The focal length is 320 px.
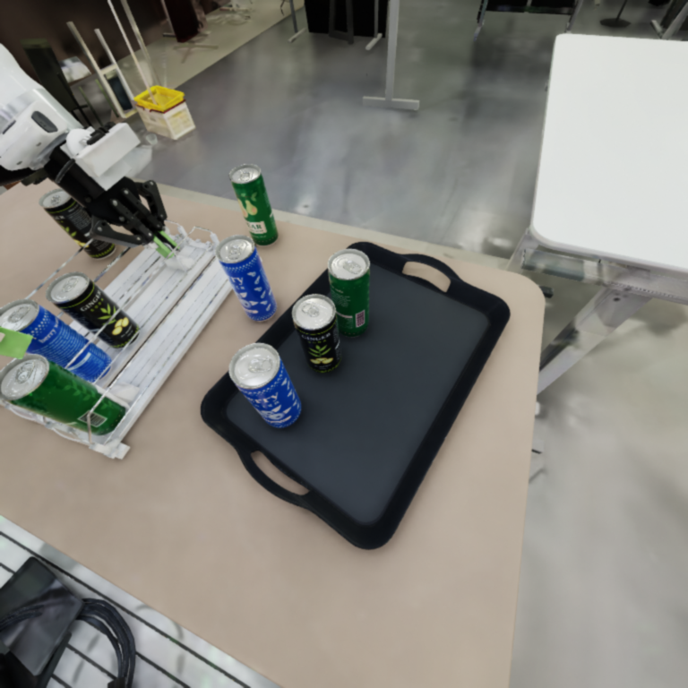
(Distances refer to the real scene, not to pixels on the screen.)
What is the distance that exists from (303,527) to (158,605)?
164mm

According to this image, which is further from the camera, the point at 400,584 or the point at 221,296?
the point at 221,296

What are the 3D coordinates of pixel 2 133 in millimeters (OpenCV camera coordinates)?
(-388, -239, 362)

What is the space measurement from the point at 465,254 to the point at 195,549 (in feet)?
6.211

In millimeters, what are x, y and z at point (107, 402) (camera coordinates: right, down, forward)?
(-297, 74, 399)

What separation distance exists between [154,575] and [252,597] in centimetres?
11.2

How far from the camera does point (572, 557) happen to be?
1.077m

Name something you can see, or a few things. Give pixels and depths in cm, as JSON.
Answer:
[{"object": "black soda can", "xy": [84, 300], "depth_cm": 40.7}, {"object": "blue water can", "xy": [271, 394], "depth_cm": 33.0}, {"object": "green soda can", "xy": [354, 300], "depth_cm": 41.0}, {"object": "black adapter box", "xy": [25, 638], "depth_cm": 41.6}]

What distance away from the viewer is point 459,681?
11.48 inches

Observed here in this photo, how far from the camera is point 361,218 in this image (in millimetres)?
2076

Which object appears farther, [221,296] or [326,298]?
[221,296]

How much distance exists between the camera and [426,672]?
0.970ft

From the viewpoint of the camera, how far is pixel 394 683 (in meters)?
0.293

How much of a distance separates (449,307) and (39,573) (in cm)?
72.8

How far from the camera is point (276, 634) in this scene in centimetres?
31.5

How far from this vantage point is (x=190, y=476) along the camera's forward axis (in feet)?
1.308

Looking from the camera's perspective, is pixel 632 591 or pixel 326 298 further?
pixel 632 591

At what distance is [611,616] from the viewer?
993mm
